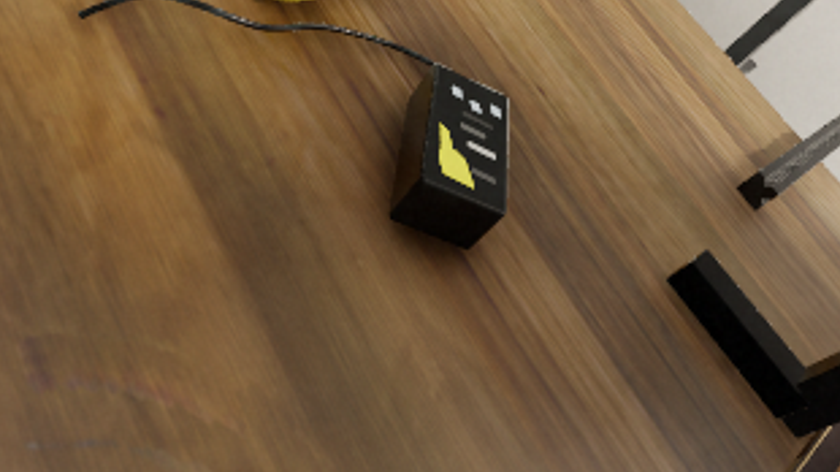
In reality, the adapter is 4.9 cm wide.
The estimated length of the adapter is 8.1 cm.
